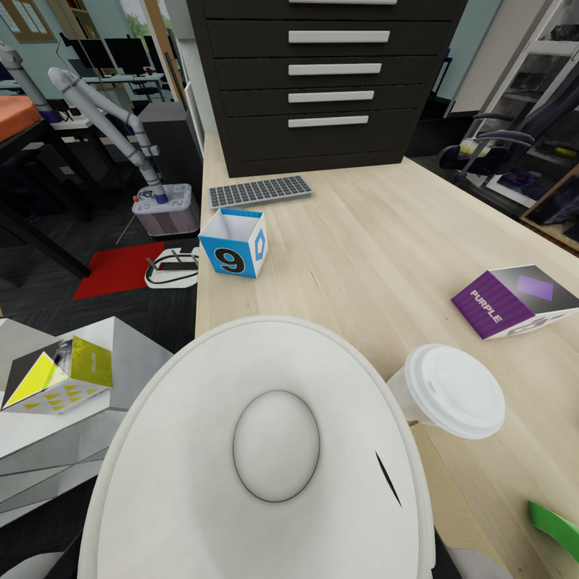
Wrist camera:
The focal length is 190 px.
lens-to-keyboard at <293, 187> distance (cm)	57
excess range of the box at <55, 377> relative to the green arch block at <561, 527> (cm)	23
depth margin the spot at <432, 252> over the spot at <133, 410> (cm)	36
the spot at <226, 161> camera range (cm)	61
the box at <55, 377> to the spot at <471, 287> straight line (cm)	83
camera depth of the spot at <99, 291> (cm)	144
